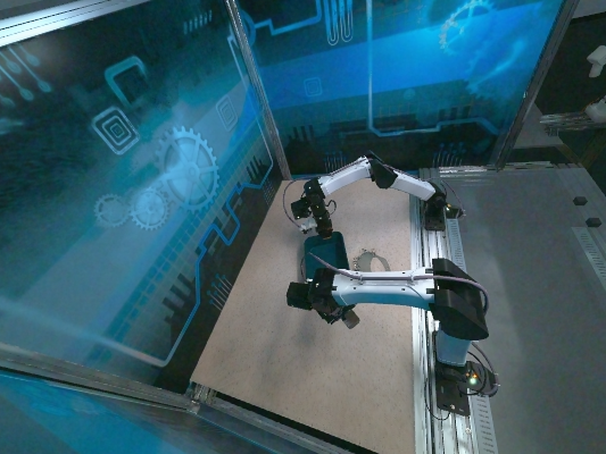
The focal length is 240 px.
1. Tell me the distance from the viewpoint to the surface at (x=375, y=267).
About 96.8 cm.
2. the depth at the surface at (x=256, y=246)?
Maybe 116.9 cm.
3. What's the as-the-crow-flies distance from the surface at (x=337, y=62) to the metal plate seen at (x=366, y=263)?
That's roughly 83.6 cm.
